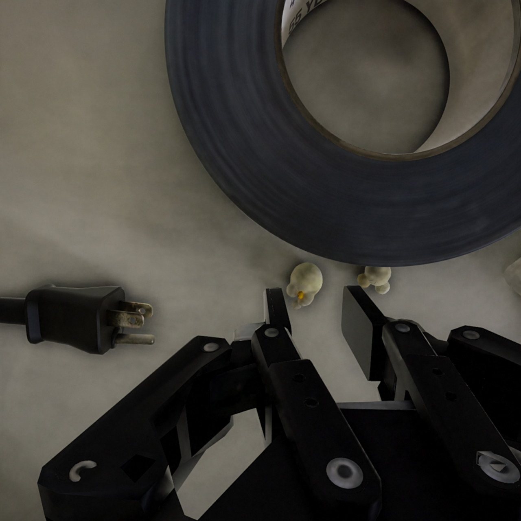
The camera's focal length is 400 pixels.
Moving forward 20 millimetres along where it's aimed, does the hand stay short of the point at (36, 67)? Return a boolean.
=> True
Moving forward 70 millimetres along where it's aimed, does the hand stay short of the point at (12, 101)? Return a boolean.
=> False
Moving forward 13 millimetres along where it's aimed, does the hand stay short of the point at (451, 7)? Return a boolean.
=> True
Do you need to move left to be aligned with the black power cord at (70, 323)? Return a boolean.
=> True
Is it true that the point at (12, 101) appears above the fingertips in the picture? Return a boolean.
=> True.
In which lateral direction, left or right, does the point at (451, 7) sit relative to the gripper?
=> Right.
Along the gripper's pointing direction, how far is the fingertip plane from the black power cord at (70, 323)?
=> 0.7 centimetres.
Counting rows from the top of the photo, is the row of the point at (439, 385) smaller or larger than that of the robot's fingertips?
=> Larger.
